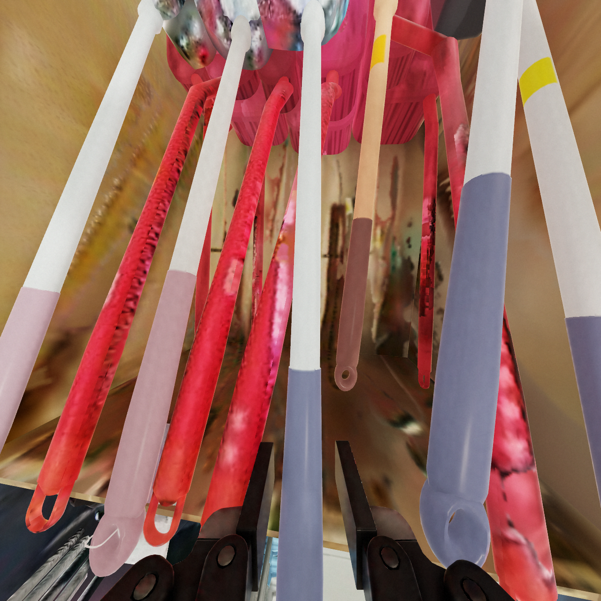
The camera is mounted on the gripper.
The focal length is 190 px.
Query: Compute the depth of the red brush @ column 228, row 274 in camera coordinates. Give it in cm. A rough figure will do. Tell me briefly.
Result: Around 13 cm.
Query: Estimate how far from the lens the blue-grey handled brush @ column 464, row 339 is. Give it in cm. A rough figure will do. Tell me briefly.
Result: It's about 8 cm away.
Query: From the camera's viewpoint, is point column 162, row 475 closer in than point column 538, row 431? (Y/N)
Result: Y
Query: For point column 495, row 332 and point column 315, row 248, whose distance to the camera is larger? Tell me briefly.
Result: Point column 315, row 248, by depth.
Query: What's the distance to point column 240, row 367 from the camera position, in cm? A rough figure will do. Tell me briefly.
Result: That's 11 cm.
Query: Let me know the depth of point column 595, row 226. Give it in cm. A rough figure will do. Tell me briefly.
Result: 10 cm, roughly.
Query: What is the depth value of point column 109, row 304, in cm? A rough figure will do. Tell me briefly.
Result: That's 13 cm.
